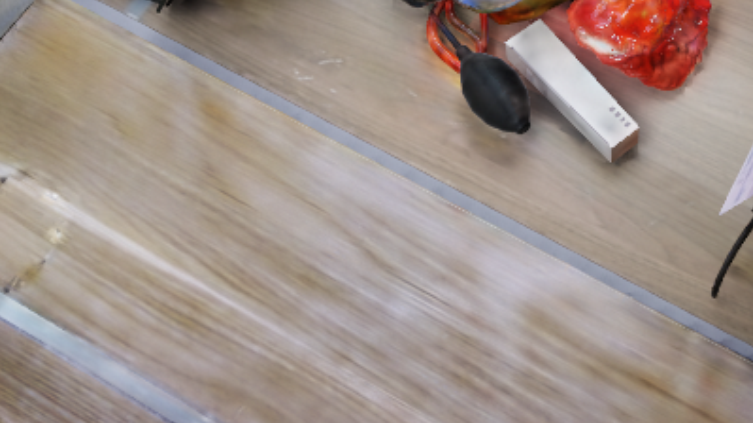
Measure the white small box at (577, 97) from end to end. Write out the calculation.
Physical size ≈ 14.6 cm
Edges: (519, 33), (626, 150)
Size in the image = √((626 − 519)² + (150 − 33)²) = 159 px
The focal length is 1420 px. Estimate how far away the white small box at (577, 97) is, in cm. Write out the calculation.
Depth = focal length × physical size / size in the image = 1420 × 14.6 / 159 = 130.4 cm
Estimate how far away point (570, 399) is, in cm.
110.2
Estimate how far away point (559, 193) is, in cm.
123.8
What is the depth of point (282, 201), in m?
1.21
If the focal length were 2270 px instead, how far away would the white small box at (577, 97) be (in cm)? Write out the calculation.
Depth = focal length × physical size / size in the image = 2270 × 14.6 / 159 = 208.4 cm
